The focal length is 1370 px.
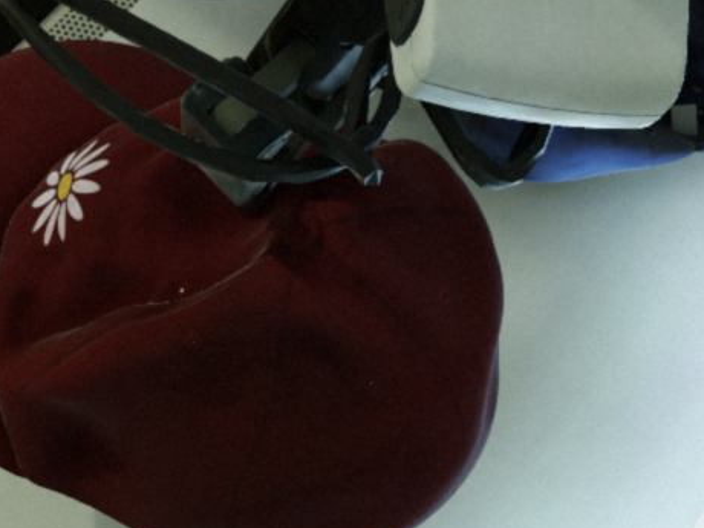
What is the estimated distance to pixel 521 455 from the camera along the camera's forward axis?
0.694 meters

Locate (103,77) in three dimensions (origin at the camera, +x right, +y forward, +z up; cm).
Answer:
(-10.5, 58.0, 7.9)

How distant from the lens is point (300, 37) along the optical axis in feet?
1.286

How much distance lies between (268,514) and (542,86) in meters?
0.245

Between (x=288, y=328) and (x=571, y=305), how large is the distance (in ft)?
1.008

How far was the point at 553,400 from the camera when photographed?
0.706 metres

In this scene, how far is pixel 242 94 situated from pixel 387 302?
172mm

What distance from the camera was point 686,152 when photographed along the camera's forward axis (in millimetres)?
713

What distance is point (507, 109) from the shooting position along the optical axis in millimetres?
304

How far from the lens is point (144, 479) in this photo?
1.659ft

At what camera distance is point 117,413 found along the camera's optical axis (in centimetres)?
49.1

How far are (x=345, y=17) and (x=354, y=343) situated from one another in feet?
0.402

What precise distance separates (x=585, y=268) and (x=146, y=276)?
309 millimetres

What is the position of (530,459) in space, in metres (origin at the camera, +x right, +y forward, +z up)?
(0.090, 0.694, -0.099)

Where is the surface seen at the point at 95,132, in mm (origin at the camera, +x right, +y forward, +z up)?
(-106, 566, 54)

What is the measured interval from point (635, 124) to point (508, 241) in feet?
1.371

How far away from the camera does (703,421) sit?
0.711m

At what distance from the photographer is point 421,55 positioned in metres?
0.292
